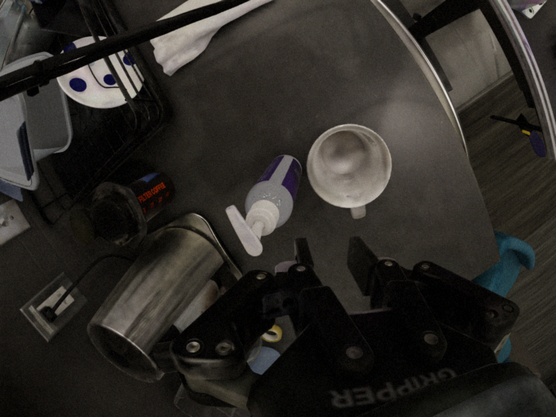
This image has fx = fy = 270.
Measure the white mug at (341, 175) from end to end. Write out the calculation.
Physical size ≈ 9.3 cm
Edge pixels: (325, 201), (372, 130)
Apparent size = √((372 − 325)² + (201 − 130)²) = 85 px
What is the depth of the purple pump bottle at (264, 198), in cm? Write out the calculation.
Physical size ≈ 4.6 cm
Edge pixels: (252, 187), (287, 220)
Apparent size = √((287 − 252)² + (220 − 187)²) = 48 px
Depth = focal length × physical size ÷ apparent size = 270 × 4.6 ÷ 48 = 25.9 cm
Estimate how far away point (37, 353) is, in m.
0.24
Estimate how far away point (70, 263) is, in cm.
36.7
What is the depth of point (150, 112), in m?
0.37
